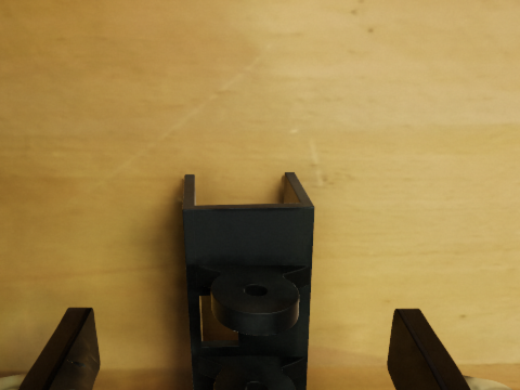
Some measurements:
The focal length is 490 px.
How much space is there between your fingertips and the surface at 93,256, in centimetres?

The surface at 93,256 is 6.2 centimeters away.

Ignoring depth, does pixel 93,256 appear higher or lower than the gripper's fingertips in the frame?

Pixel 93,256 is higher in the frame.

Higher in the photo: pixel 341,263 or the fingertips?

In the photo, pixel 341,263 appears higher than the fingertips.

